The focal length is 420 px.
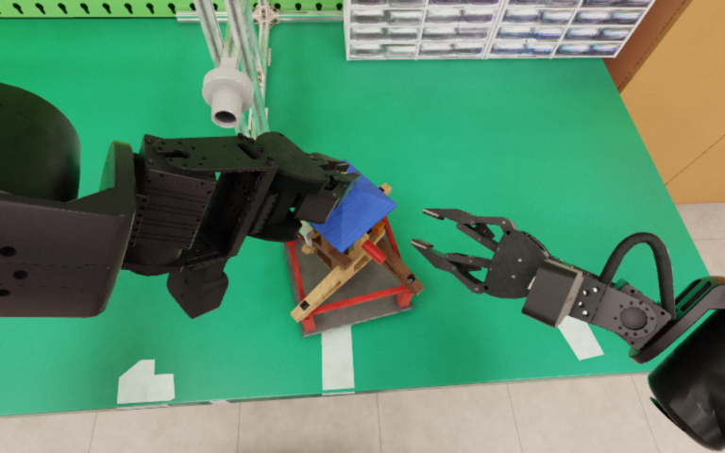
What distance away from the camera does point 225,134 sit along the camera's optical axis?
0.859m

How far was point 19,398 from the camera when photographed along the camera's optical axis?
60.9 cm

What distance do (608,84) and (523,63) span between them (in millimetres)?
200

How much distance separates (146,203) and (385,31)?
31.57 inches

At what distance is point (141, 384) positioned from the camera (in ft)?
2.050

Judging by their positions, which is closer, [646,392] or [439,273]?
[439,273]

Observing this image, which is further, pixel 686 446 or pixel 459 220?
pixel 686 446

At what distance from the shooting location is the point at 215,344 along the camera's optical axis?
65.8 centimetres

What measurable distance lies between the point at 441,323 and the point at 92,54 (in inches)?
37.90

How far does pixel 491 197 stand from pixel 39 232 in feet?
2.431

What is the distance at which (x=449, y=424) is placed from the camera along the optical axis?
1.368 metres

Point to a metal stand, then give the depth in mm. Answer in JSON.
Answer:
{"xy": [220, 83], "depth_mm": 560}

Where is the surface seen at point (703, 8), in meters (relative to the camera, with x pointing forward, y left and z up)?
(0.952, -0.777, 0.497)

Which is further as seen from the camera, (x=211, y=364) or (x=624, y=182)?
(x=624, y=182)

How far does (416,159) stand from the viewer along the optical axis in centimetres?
85.0

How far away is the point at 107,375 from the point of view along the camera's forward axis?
0.630 m

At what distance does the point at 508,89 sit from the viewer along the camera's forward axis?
37.72 inches

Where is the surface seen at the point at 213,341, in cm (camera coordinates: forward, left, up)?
(66.0, 23.5, -18.1)

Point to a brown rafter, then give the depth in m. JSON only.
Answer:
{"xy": [397, 270], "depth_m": 0.603}
